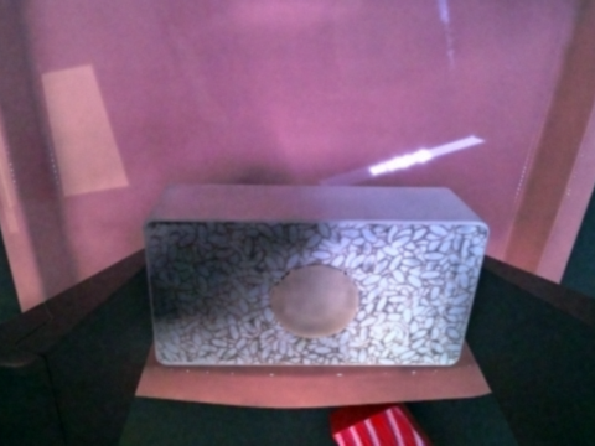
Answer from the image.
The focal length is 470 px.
Question: Which is nearer in depth, point 197,110 or point 564,429?
A. point 564,429
B. point 197,110
Answer: A.

Question: What's the spatial distance between point 564,429 and point 197,110?
A. 5.6 centimetres
B. 1.8 centimetres
C. 3.2 centimetres
D. 10.0 centimetres
Answer: D.

Question: How far are point 558,26 and point 260,48 from each other?
A. 14.9 centimetres
B. 31.3 centimetres
C. 3.4 centimetres
D. 7.1 centimetres
Answer: D.

